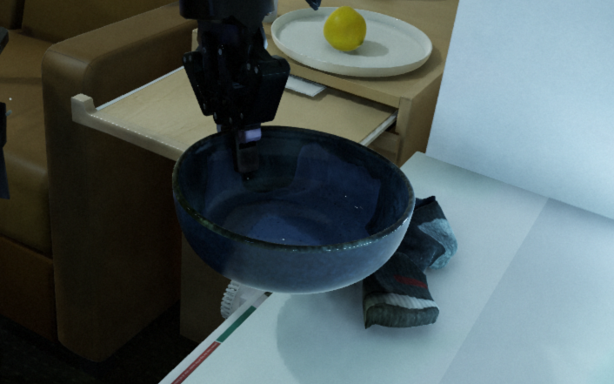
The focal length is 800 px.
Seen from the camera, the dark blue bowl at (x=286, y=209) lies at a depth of 67 cm.
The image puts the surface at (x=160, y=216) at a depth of 157 cm.
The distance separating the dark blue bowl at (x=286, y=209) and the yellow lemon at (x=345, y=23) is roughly 64 cm.
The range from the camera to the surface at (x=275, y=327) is 65 cm.
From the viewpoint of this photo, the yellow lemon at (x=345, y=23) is 125 cm away.
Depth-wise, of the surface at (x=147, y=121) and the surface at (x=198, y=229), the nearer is the surface at (x=198, y=229).
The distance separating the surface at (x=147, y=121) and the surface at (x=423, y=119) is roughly 43 cm.
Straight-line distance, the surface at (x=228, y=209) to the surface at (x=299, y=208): 6 cm.
